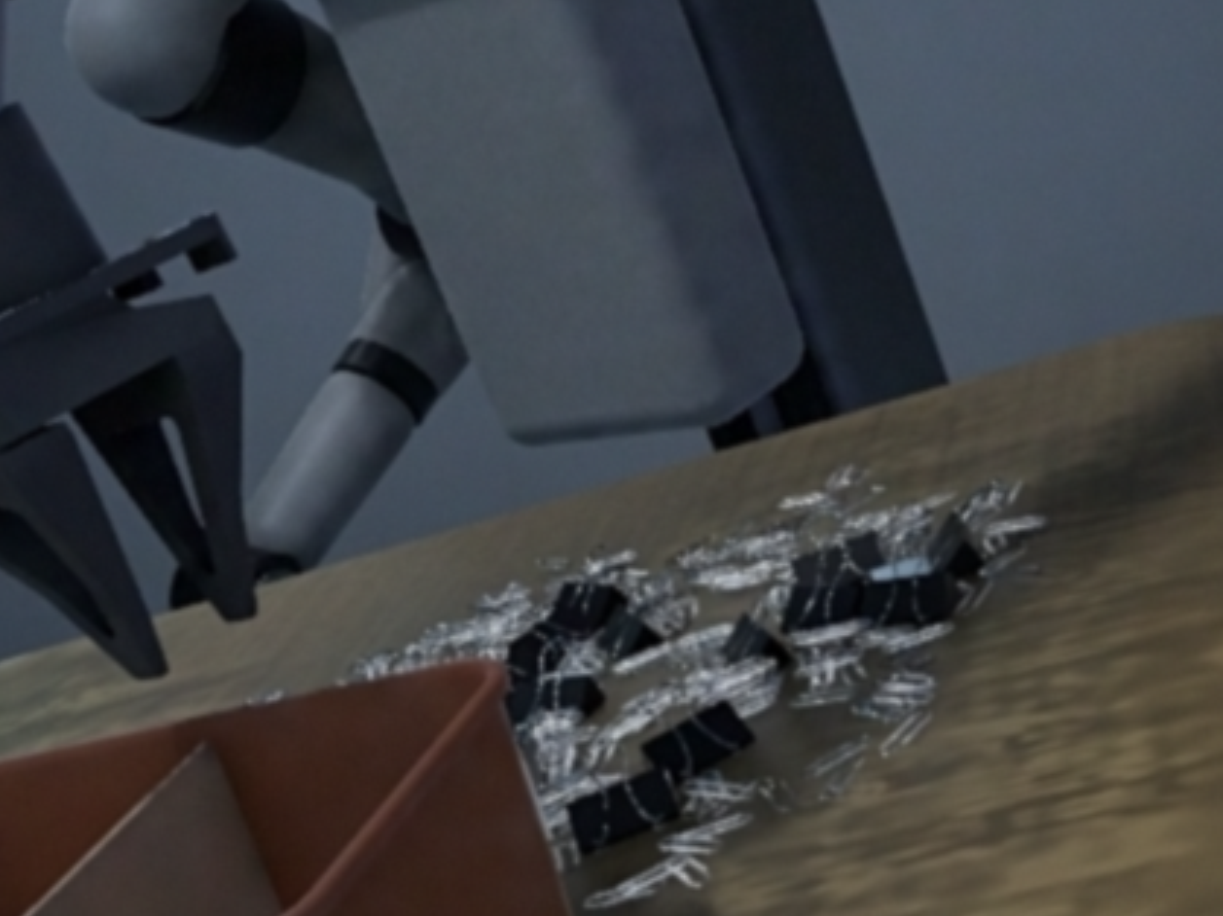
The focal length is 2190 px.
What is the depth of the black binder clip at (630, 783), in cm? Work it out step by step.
Real size ≈ 3.2 cm
Edges: (566, 811), (665, 769)
Size in the image = √((665 − 566)² + (811 − 769)²) = 108 px
Depth = focal length × real size ÷ size in the image = 2190 × 3.2 ÷ 108 = 64.9 cm
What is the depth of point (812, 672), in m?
0.710
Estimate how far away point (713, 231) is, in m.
1.080
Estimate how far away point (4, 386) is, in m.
0.525
